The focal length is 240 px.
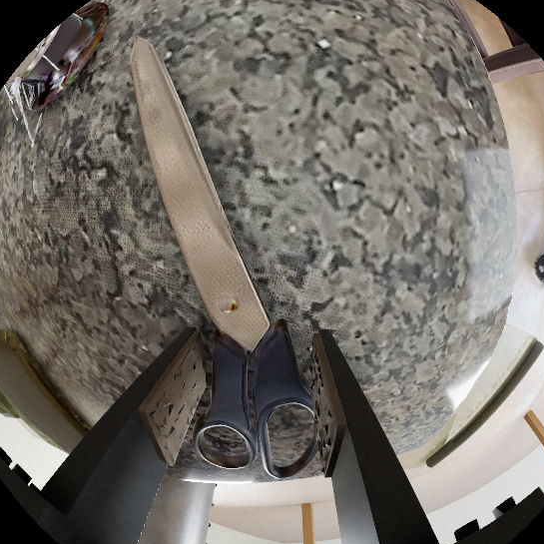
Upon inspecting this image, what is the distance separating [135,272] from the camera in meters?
0.10

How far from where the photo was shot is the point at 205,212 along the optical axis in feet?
0.23

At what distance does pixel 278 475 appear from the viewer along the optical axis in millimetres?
116

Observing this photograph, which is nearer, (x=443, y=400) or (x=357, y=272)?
(x=357, y=272)

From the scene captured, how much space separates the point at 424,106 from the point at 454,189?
38 millimetres

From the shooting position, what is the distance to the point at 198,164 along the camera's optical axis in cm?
6.4

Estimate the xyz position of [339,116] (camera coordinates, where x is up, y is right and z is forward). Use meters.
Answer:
(0.058, 0.024, 0.073)

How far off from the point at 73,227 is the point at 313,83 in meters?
0.13

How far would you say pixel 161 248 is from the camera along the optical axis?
9.3 centimetres

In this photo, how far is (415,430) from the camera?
5.33 inches

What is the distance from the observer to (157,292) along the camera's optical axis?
0.10 metres

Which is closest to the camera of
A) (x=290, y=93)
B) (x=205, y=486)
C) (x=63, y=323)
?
(x=290, y=93)

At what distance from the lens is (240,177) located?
0.271ft

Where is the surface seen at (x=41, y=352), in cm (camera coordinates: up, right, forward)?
(-6.5, -20.2, 12.7)

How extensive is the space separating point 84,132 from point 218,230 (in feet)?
0.30

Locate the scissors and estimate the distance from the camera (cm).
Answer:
[172,158], 6.3 cm

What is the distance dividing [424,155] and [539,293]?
6.221 feet
